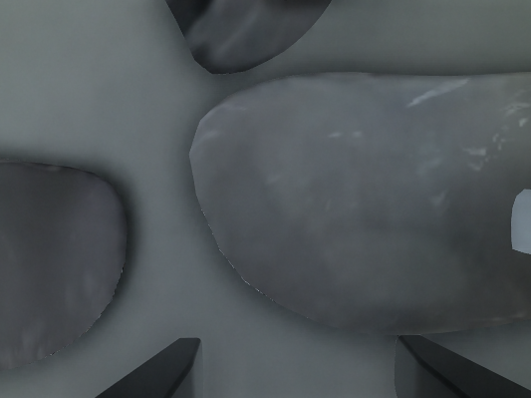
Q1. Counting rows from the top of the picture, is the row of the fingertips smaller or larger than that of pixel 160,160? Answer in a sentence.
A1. The row number is larger for the fingertips.

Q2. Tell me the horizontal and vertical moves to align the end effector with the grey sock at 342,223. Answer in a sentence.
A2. In the wrist camera view, aligning the jaws with the grey sock at 342,223 takes a move of 0.013 meters to the right and 0.016 meters up.

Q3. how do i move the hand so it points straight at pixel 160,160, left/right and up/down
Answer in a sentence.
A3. You point straight at pixel 160,160 after moving 0.031 meters to the left and 0.030 meters up.

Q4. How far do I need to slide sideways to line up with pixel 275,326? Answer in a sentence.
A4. The side-to-side move that centers the gripper on pixel 275,326 is 0.003 meters to the left.

